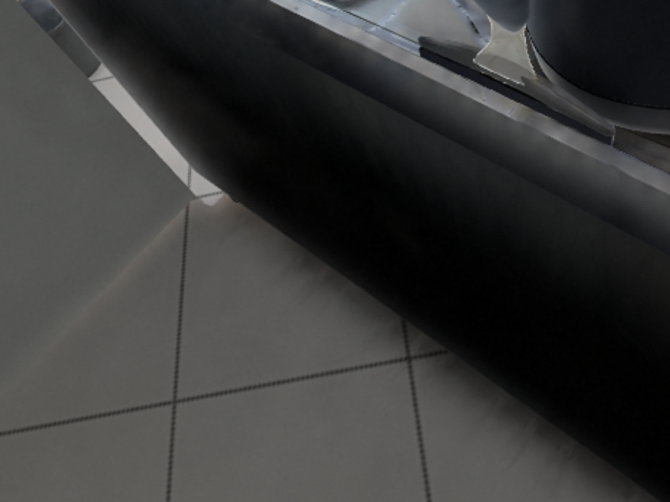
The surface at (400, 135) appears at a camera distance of 0.43 m.
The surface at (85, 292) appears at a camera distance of 1.35 m.
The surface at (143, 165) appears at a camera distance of 1.27 m.
